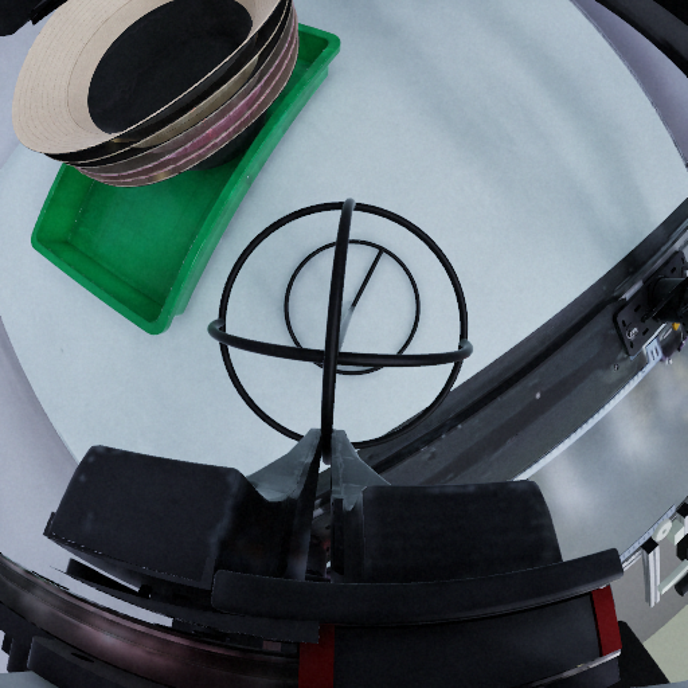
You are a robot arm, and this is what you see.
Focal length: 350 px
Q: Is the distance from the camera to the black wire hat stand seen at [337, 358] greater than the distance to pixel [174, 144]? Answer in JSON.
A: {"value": false}
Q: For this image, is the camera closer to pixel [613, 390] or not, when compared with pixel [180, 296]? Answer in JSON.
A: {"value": false}
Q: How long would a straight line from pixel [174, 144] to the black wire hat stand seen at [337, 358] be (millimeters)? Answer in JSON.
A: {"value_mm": 249}
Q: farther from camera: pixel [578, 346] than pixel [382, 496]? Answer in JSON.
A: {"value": true}
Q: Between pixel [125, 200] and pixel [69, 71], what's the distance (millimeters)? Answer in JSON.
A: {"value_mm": 191}
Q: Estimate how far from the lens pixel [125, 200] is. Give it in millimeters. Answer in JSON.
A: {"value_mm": 350}
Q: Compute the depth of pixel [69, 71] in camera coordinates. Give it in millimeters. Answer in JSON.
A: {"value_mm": 174}
